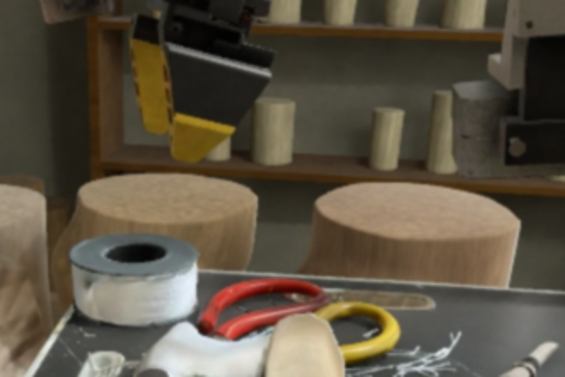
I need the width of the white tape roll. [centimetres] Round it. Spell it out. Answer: eight centimetres
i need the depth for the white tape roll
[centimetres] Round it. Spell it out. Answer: fifty-four centimetres
